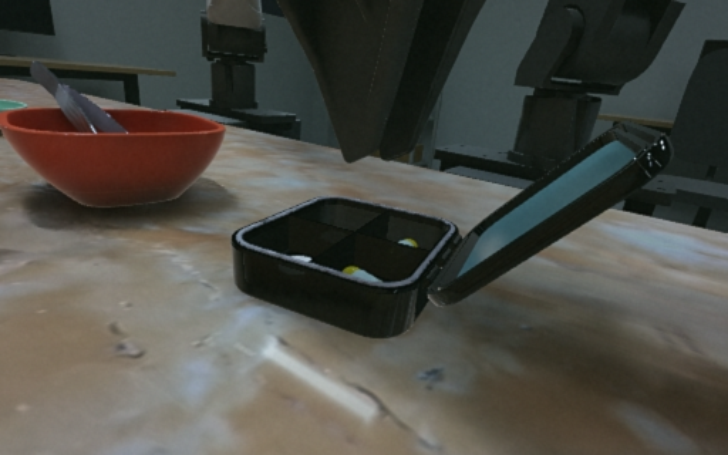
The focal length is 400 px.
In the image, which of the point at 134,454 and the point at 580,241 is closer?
the point at 134,454

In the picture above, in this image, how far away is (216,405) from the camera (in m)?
0.088

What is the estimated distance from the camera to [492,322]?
0.425 ft

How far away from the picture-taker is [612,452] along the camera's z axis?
86 mm

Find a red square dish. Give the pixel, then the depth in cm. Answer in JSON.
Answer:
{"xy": [142, 164], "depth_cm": 17.8}

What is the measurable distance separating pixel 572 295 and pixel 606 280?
0.027 m

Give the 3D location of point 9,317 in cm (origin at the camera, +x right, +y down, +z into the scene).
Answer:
(-9.5, 2.4, 10.9)

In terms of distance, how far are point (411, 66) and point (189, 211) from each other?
0.136 meters

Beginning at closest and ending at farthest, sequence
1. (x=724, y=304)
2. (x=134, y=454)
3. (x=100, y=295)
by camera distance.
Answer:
(x=134, y=454)
(x=100, y=295)
(x=724, y=304)

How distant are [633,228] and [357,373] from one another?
0.219 metres

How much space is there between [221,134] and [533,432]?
7.10 inches

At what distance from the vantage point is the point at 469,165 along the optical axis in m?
0.383

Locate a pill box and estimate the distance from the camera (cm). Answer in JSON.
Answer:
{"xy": [293, 280], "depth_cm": 11.9}

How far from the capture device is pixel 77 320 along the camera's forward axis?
110mm

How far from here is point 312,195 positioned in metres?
0.244

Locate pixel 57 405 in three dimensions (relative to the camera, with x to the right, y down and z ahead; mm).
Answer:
(-63, 37, 84)

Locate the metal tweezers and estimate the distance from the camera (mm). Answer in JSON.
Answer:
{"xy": [77, 107], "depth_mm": 207}

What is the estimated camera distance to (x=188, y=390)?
3.58 inches

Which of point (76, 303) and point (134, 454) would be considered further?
point (76, 303)

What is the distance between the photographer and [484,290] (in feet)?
0.490
